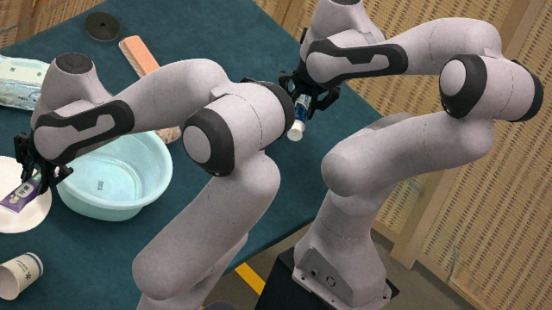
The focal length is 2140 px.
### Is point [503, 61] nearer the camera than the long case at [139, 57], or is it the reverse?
point [503, 61]

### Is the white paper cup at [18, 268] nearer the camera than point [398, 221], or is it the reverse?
white paper cup at [18, 268]

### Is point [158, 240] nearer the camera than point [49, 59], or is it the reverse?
point [158, 240]

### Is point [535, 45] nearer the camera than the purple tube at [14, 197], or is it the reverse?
purple tube at [14, 197]

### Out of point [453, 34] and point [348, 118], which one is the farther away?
point [348, 118]

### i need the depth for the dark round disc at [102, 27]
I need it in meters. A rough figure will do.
4.7

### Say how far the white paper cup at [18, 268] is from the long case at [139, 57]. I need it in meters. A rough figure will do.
0.7

